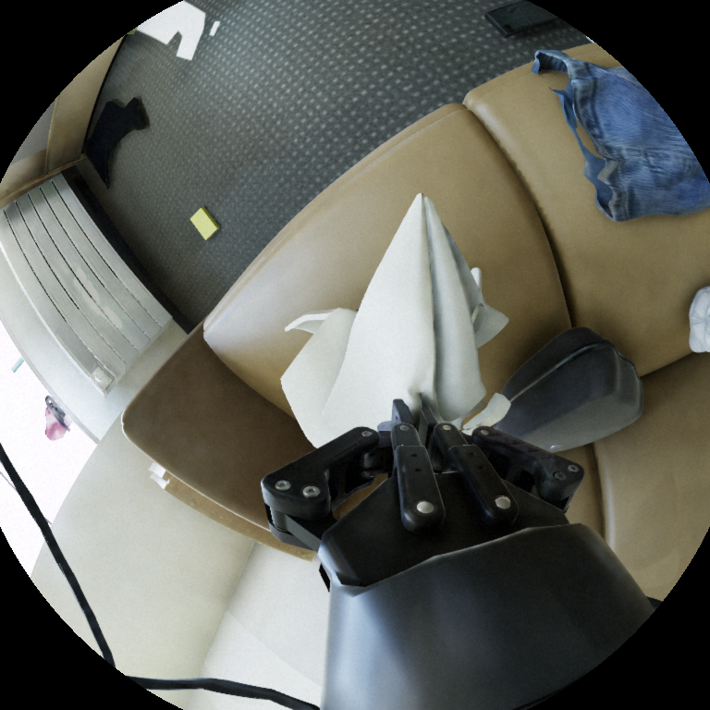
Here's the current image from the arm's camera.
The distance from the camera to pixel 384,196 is 24 centimeters.
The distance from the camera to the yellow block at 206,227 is 77 centimeters.
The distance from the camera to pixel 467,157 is 19 centimeters.
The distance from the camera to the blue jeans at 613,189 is 12 centimeters.
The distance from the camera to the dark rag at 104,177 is 67 centimeters.
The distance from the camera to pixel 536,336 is 29 centimeters.
